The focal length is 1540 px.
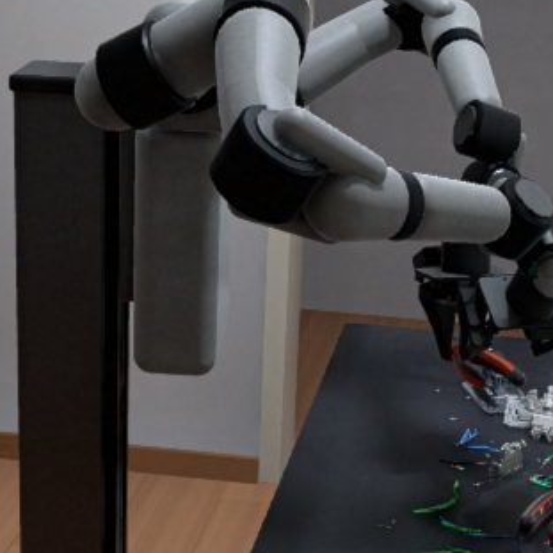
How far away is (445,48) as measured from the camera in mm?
1820

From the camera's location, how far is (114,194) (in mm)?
1713

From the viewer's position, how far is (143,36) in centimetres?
152.1

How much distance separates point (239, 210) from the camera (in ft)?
4.26

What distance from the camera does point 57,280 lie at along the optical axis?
5.697 feet

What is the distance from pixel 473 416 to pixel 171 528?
1.57 meters

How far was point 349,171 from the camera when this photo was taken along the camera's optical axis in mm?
1304

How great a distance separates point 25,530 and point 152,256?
38.7 centimetres

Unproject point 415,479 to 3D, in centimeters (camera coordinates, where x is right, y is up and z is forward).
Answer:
(15.8, -23.2, 174.8)

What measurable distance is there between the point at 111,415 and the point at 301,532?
302mm

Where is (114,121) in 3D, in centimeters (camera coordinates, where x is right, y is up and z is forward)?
(-16.2, 15.5, 156.0)

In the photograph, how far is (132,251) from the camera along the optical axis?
5.614 feet

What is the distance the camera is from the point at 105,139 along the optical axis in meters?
1.70

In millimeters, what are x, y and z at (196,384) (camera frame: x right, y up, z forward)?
(-186, -253, 3598)

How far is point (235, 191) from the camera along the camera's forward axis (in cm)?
129.1
